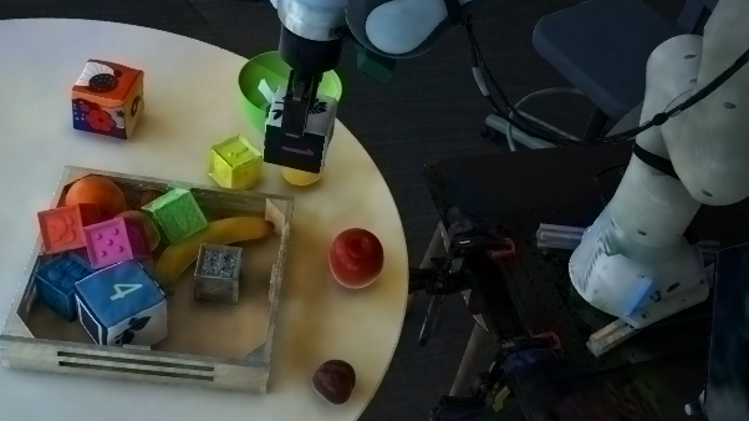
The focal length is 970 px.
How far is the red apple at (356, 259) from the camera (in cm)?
129.9
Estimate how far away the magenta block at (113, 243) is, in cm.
117.7
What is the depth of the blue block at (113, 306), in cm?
116.4
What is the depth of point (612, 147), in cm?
172.2
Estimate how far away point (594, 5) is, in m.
2.749
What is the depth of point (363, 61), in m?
1.109
